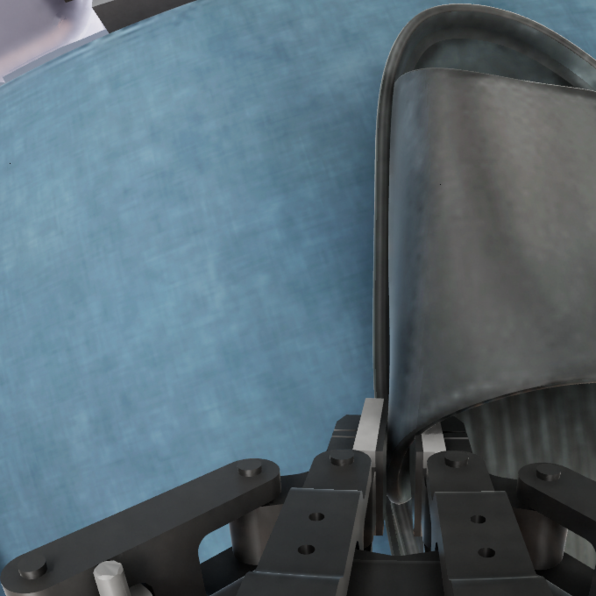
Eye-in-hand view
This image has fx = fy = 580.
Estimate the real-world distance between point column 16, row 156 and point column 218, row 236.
110 mm.
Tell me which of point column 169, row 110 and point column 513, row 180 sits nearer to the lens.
Point column 513, row 180.
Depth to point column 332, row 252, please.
213 mm.
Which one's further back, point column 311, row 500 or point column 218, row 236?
Point column 218, row 236.
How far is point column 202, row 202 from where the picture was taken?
223 mm.
